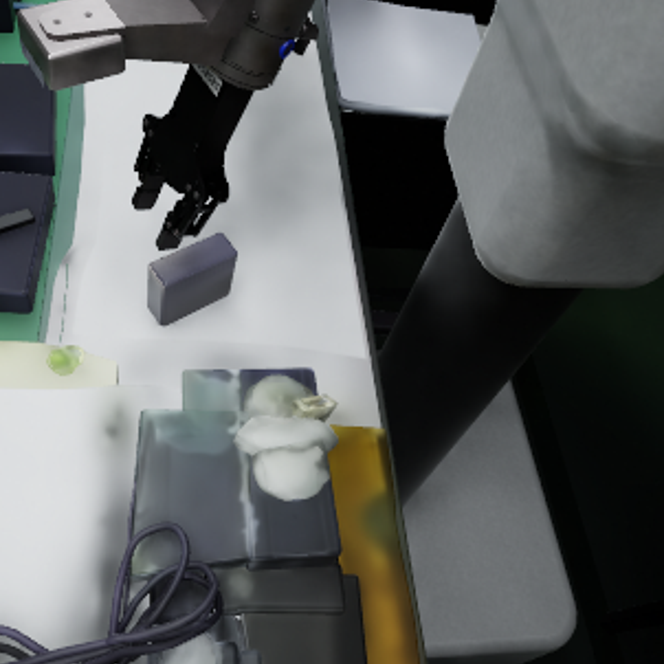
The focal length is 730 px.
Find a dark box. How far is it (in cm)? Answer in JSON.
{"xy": [280, 508], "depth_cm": 48.9}
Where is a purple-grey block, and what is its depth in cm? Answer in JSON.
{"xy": [207, 284], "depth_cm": 62.0}
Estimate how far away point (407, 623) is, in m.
0.521
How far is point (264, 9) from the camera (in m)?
0.438
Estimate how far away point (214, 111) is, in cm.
48.6
